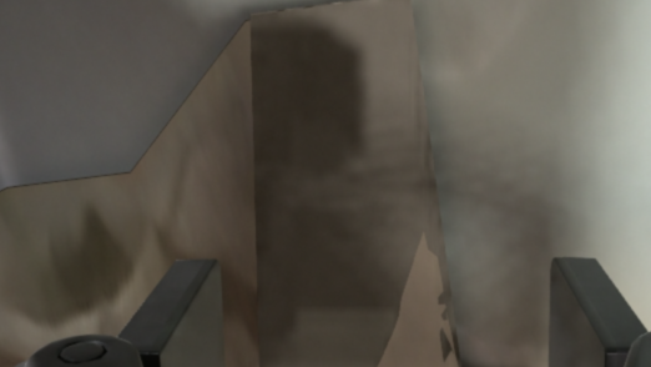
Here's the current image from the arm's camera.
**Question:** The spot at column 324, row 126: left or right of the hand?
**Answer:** Relative to my fingers, the spot at column 324, row 126 is on my left.

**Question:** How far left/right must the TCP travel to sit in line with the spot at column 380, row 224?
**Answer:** Relative to the jaws, the side-to-side position of the spot at column 380, row 224 is 0.3 centimeters to the left.

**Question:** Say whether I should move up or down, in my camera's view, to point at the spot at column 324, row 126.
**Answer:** Pointing the TCP at the spot at column 324, row 126 means moving it in the image up.

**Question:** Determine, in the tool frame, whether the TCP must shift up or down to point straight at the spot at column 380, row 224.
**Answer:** For pointing at the spot at column 380, row 224, the required vertical shift in the gripper frame is down.

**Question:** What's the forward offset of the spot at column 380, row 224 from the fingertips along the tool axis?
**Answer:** To be level with the spot at column 380, row 224, the gripper must still advance 10.2 centimeters.

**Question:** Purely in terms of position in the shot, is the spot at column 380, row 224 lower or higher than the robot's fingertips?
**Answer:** The spot at column 380, row 224 is higher in the shot.

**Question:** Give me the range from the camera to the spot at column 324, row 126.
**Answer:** Along the camera's viewing axis, the spot at column 324, row 126 is 24.5 centimeters out.

